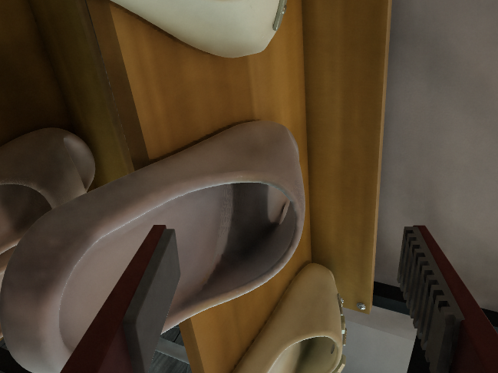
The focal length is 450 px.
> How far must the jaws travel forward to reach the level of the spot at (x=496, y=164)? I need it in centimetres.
31.6 cm
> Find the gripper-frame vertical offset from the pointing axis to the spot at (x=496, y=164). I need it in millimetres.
down by 104 mm
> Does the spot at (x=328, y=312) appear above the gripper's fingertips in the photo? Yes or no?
no
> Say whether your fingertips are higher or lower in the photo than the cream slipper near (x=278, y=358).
higher
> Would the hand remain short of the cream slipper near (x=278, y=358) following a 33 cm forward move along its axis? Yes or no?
no
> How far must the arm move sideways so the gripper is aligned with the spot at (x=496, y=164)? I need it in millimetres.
right by 223 mm
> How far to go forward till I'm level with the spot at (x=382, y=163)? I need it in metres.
0.370 m
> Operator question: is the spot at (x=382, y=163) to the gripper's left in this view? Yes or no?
no
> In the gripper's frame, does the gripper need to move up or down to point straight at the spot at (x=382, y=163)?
down
